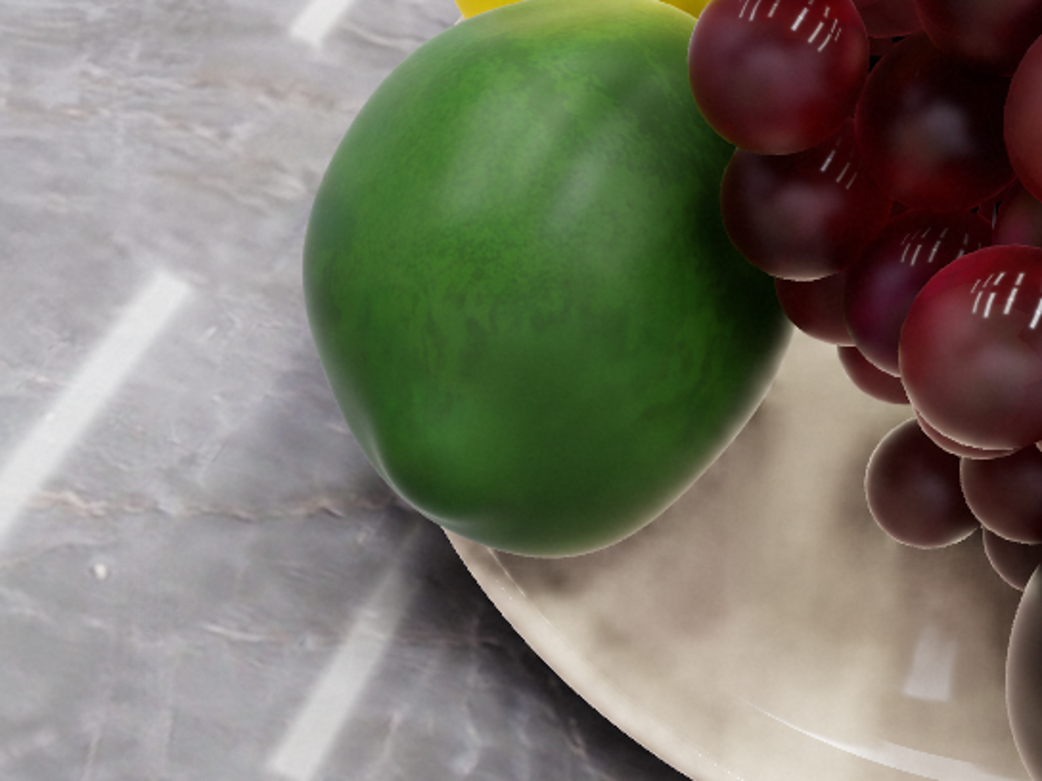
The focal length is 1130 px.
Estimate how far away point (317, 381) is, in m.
0.19
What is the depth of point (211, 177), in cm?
20.7
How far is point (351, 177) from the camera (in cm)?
13.2
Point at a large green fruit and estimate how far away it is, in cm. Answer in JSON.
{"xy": [581, 228], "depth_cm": 12.0}
